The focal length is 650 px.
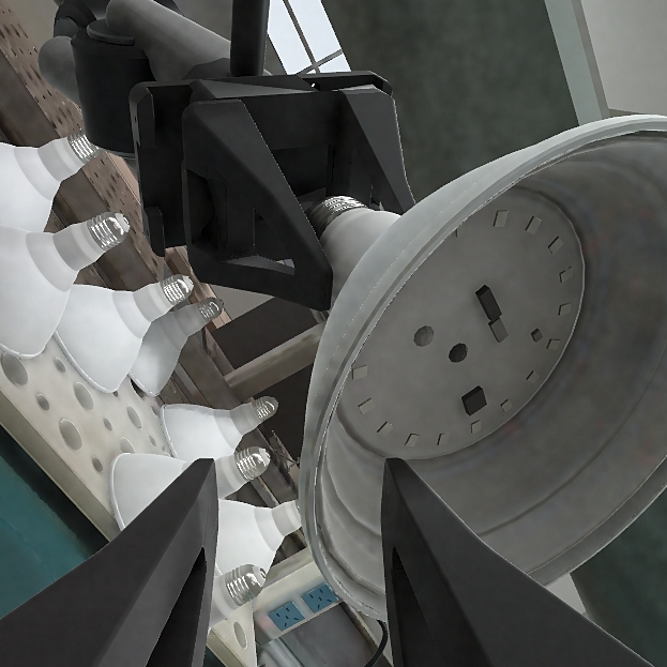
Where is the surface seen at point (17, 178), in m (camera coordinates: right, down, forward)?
(-0.272, -0.134, 0.561)

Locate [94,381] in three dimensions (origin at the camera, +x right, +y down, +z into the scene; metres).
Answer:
(-0.223, 0.045, 0.607)

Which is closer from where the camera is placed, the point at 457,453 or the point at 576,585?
the point at 457,453

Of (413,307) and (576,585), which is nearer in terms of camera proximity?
(413,307)

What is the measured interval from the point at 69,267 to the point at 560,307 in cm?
43.1

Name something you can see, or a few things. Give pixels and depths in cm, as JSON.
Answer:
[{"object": "white bulb", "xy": [38, 257], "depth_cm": 49.3}]

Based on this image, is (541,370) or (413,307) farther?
(541,370)

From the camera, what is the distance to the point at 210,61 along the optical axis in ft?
0.916

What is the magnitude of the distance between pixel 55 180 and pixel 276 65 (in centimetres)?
56.2

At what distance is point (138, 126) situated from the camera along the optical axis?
0.228 m

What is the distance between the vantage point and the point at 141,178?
0.807 ft

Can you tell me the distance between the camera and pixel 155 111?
23.4 cm

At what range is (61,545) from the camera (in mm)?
500

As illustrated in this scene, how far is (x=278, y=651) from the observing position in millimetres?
847

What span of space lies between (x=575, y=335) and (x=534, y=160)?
9.4cm

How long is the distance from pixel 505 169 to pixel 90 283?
731 millimetres

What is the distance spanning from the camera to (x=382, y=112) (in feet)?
0.763

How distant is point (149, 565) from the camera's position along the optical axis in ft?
0.234
